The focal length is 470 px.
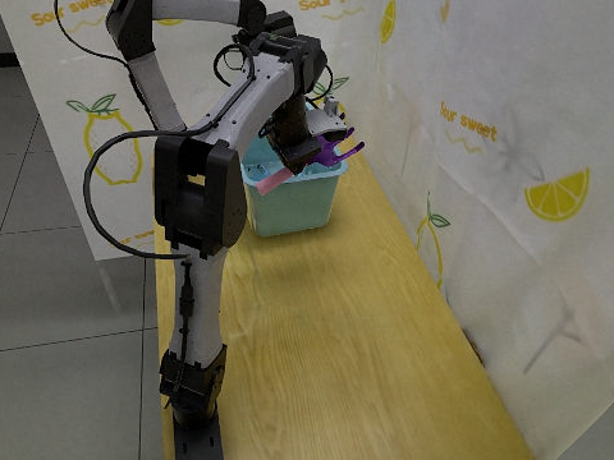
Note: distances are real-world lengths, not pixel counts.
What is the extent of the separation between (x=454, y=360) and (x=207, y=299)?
0.52 metres

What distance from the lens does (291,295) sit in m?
0.98

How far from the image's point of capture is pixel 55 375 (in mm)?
1611

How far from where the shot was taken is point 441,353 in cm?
89.7

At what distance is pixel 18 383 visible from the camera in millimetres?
1582

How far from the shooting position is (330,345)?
0.90 m

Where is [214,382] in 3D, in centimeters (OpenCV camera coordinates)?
(-13.4, 22.1, 68.5)

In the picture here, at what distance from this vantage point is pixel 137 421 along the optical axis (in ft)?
4.97

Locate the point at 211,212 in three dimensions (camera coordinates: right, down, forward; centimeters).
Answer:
(-10.6, -1.9, 52.9)

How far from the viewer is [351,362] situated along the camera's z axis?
2.866 ft

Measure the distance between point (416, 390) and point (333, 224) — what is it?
1.459ft

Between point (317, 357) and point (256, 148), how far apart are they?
1.998 ft

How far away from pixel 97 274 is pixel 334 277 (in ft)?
4.21

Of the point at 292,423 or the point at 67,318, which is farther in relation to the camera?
the point at 67,318

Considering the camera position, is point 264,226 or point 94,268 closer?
point 264,226

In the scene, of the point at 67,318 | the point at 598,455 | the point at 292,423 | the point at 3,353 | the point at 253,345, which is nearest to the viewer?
the point at 292,423

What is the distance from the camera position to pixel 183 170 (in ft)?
1.82

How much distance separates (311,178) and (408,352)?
397 mm

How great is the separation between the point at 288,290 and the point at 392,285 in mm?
224

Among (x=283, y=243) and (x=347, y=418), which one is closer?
(x=347, y=418)

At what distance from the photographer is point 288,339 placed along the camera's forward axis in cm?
90.2

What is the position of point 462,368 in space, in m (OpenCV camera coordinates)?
(0.292, 0.260, 0.876)

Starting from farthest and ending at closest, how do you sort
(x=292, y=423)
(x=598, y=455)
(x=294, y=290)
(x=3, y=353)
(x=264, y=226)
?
(x=3, y=353) > (x=598, y=455) > (x=264, y=226) > (x=294, y=290) > (x=292, y=423)
